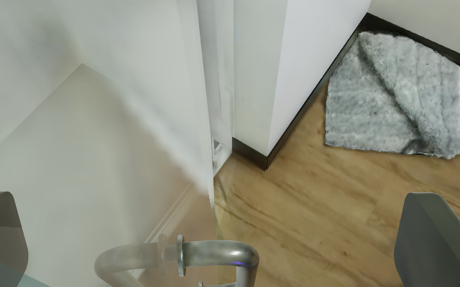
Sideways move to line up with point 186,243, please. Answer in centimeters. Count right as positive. -2.9
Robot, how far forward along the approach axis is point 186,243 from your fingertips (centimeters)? 17.0
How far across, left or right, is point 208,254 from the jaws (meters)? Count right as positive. -0.012
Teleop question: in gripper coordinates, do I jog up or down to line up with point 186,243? down
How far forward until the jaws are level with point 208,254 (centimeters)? 16.1
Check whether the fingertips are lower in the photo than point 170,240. no
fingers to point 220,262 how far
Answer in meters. 0.234
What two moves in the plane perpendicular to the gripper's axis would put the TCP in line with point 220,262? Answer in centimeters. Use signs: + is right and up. -0.3, -17.0
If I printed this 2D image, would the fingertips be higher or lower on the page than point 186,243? higher
